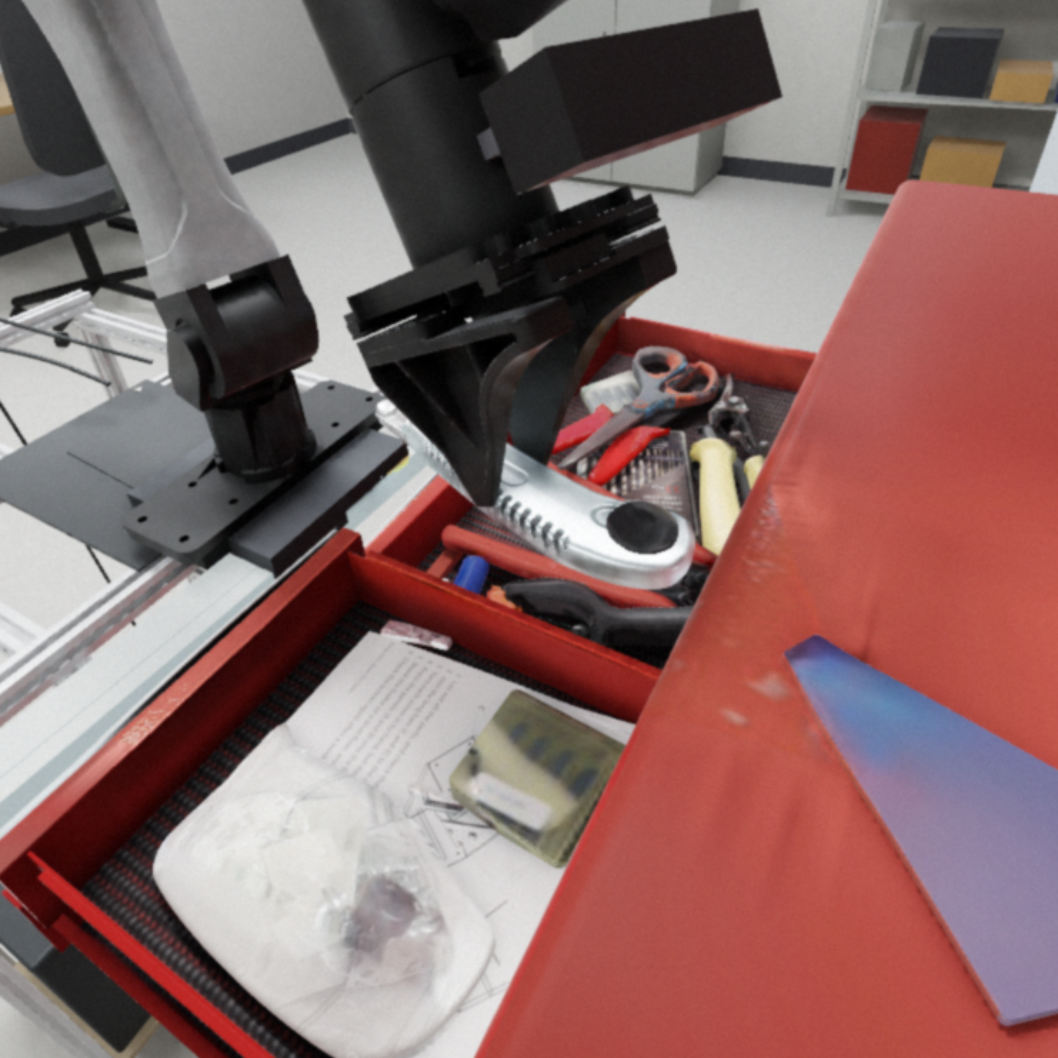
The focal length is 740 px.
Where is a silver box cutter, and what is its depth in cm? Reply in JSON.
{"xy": [627, 531], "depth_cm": 28.8}
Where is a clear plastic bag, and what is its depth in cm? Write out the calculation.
Pixel: (257, 873)
Endpoints: (215, 791), (446, 1022)
Size in pixels = sqrt((446 - 215)^2 + (1022 - 791)^2) = 327 px
True size: about 11.4 cm
Depth = focal length * true size / size in pixels = 740 * 11.4 / 327 = 25.8 cm
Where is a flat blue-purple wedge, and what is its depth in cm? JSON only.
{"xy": [975, 807], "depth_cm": 15.6}
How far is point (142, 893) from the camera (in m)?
0.257
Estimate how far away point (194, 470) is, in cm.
51.8
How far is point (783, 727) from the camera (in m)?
0.176
